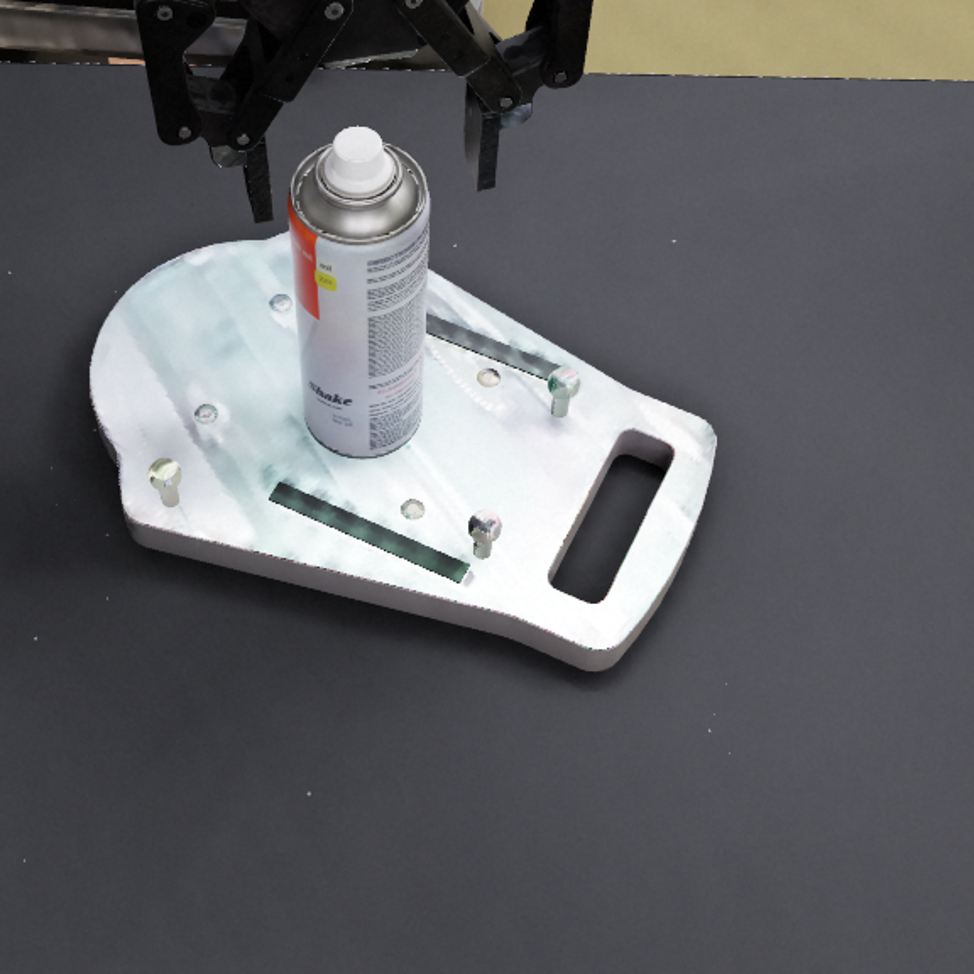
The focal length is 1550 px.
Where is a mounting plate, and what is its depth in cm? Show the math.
Pixel: (230, 420)
Edge pixels: (93, 353), (696, 523)
Size in pixels = √((696 − 93)² + (523 − 353)²) = 627 px
Physical size ≈ 27.8 cm
Distance = focal length × physical size ÷ size in pixels = 1550 × 27.8 ÷ 627 = 68.7 cm
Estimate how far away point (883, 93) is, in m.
0.816
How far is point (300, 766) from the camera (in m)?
0.621
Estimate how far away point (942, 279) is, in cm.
74.9
